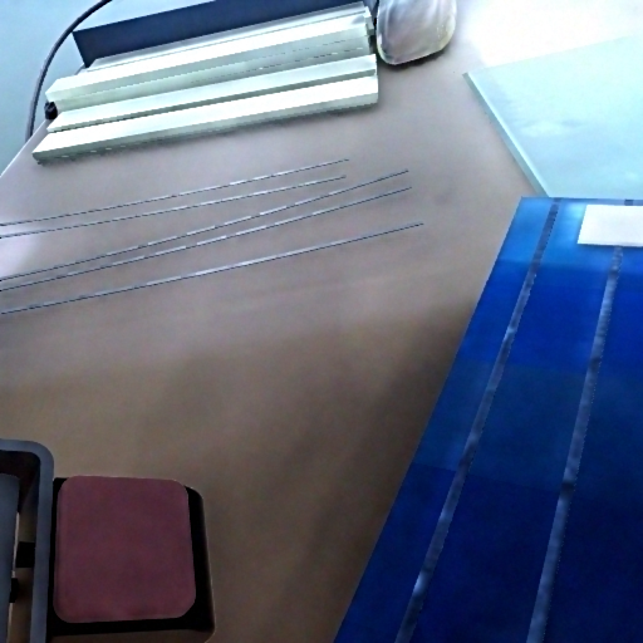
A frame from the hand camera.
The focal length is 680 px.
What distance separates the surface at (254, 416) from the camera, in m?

0.187 m

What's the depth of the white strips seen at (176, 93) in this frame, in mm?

398 mm

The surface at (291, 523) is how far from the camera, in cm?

15.7 cm

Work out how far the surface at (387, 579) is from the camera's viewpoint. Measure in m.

0.105 m

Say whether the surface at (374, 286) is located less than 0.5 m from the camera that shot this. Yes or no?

yes

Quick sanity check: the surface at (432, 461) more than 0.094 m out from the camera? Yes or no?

yes

